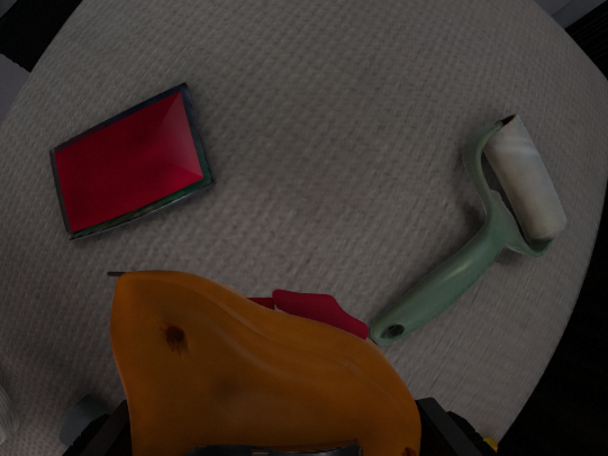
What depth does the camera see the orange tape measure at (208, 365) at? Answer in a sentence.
The orange tape measure at (208, 365) has a depth from the camera of 49 millimeters.
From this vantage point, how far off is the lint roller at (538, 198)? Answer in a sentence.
Relative to the camera, the lint roller at (538, 198) sits at a depth of 196 millimeters.
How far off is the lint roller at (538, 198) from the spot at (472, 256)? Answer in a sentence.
The distance of the spot at (472, 256) from the lint roller at (538, 198) is about 79 millimeters.
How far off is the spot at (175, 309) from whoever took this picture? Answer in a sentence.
The camera sees the spot at (175, 309) at a depth of 51 millimeters.
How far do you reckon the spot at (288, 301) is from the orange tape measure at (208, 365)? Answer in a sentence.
The spot at (288, 301) and the orange tape measure at (208, 365) are 21 millimeters apart.
